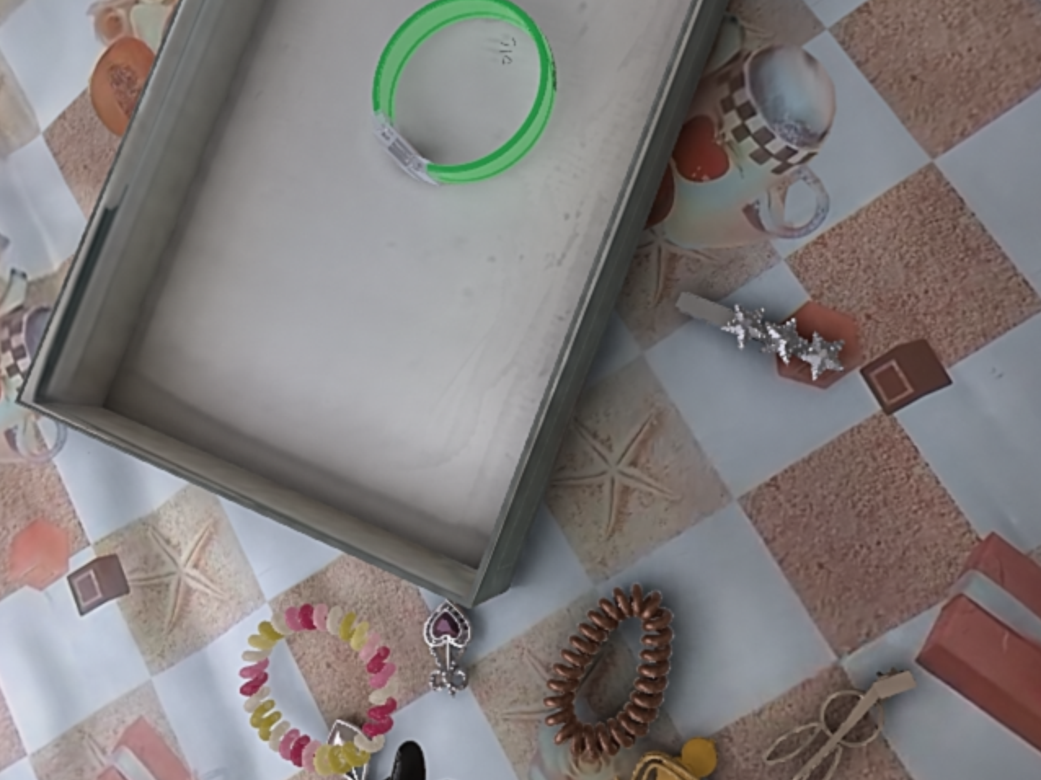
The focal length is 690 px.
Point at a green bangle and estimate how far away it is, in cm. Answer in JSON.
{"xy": [394, 59], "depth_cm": 29.6}
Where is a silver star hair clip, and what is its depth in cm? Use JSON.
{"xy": [779, 343], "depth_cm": 25.3}
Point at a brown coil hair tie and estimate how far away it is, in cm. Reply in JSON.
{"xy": [601, 743], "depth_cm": 25.0}
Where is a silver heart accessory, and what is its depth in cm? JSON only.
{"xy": [441, 630], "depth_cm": 27.2}
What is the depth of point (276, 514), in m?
0.257
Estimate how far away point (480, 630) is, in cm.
27.7
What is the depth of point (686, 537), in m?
0.264
